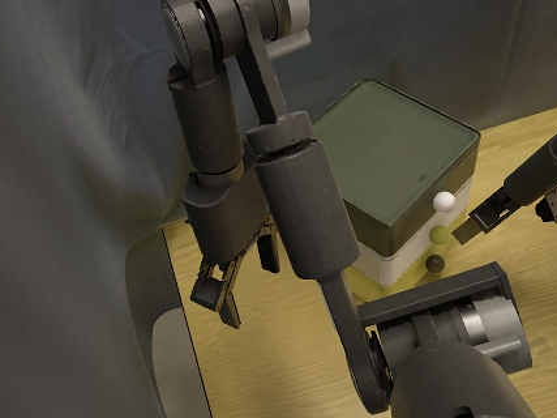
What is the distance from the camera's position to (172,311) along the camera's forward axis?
1.844 meters

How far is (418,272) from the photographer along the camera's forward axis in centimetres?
93.5

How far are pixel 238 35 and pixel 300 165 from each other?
106 mm

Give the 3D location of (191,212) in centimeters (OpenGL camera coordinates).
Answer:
(-7.8, -0.3, -56.6)

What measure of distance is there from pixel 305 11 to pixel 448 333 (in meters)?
0.280

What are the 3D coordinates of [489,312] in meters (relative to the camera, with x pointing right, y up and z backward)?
(0.172, -0.085, -0.515)

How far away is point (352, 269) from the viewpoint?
911 millimetres

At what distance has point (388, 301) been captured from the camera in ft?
1.789

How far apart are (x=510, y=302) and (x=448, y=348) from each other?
0.130 meters

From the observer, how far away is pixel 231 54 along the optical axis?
1.578 ft

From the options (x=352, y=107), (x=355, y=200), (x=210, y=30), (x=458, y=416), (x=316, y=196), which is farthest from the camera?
(x=352, y=107)

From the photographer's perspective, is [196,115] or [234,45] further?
[196,115]

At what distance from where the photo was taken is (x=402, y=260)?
857 mm

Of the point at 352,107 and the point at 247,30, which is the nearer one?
the point at 247,30

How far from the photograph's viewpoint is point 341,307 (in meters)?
0.515

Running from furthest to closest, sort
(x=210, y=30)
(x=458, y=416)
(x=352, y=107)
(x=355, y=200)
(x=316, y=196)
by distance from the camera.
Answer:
1. (x=352, y=107)
2. (x=355, y=200)
3. (x=316, y=196)
4. (x=210, y=30)
5. (x=458, y=416)

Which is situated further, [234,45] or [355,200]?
[355,200]

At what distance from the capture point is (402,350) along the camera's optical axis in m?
0.519

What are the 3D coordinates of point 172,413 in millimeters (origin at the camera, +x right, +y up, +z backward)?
(-274, -529, -1654)

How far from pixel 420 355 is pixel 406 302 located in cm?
11.6

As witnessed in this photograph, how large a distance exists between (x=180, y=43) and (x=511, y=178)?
16.32 inches

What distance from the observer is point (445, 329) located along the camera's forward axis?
519mm

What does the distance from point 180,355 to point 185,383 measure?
0.083 m
